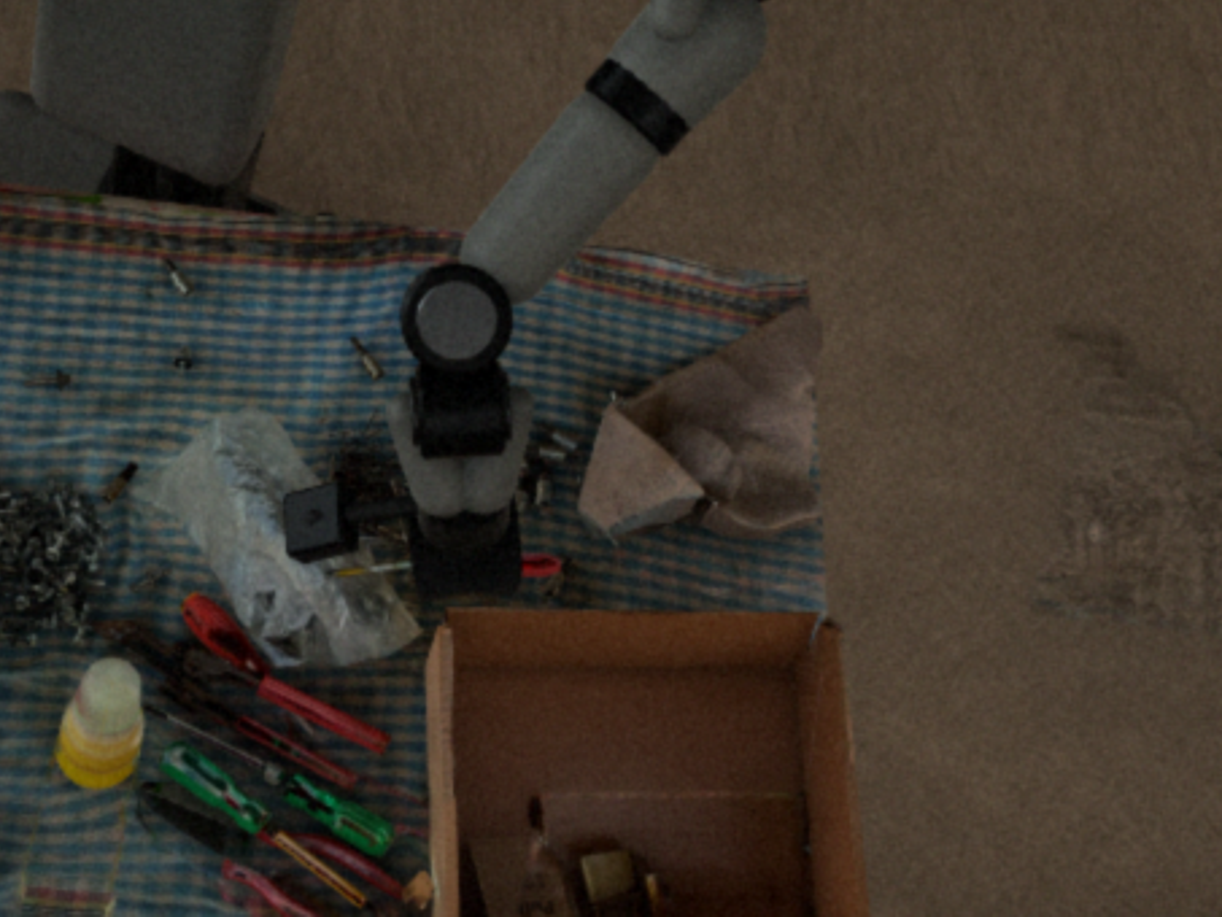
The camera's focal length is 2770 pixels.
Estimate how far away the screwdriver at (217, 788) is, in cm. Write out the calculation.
Real size ≈ 8.0 cm
Opposite edges: (164, 750), (266, 822)
Size in the image = √((266 - 164)² + (822 - 750)²) = 125 px
Distance = focal length · real size / size in the image = 2770 · 8.0 / 125 = 177.3 cm
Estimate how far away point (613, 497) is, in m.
1.935
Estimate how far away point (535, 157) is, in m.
1.590
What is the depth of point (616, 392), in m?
2.002
